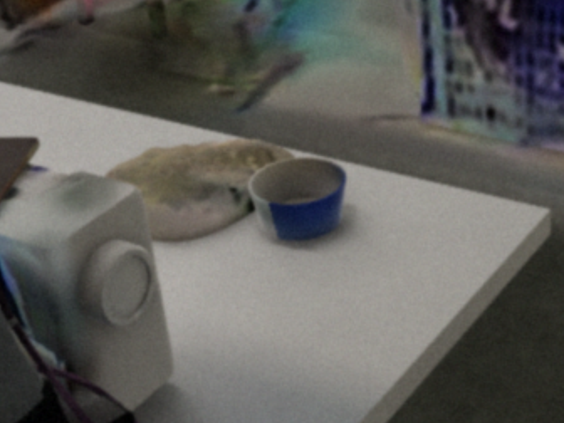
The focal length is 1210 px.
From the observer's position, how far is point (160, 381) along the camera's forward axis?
47.71 inches

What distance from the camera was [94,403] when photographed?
3.337 feet

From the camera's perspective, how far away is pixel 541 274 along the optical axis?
2.661 meters

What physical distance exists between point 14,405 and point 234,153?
743 millimetres

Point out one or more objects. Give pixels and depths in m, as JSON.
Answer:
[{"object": "round tub", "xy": [318, 187], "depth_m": 1.529}, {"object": "handwheel", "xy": [118, 267], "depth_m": 1.084}]

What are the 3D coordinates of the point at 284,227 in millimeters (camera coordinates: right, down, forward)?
(3, 19, 1449)

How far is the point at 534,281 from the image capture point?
103.99 inches

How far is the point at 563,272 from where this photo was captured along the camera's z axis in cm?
265.7

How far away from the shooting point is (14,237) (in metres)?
1.069

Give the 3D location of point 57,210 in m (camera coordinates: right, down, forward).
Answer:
(-0.202, -0.001, 1.103)

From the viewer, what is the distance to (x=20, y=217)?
109.9 centimetres

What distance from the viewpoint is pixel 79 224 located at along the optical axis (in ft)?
3.536

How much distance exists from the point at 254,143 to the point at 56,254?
58.9cm
